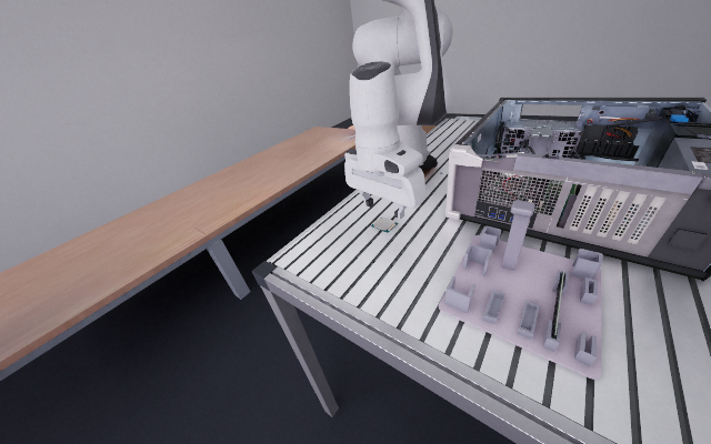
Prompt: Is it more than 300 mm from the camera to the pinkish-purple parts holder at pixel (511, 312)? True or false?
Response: True

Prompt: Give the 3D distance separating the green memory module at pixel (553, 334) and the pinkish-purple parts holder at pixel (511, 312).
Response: 64 mm

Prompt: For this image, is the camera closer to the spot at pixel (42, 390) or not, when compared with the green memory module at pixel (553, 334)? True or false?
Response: False

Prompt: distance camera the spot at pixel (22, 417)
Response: 1187 mm

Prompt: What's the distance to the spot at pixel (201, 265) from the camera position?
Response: 1892 mm

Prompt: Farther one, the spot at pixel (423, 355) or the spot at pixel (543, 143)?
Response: The spot at pixel (543, 143)

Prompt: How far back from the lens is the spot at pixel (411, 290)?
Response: 488 mm

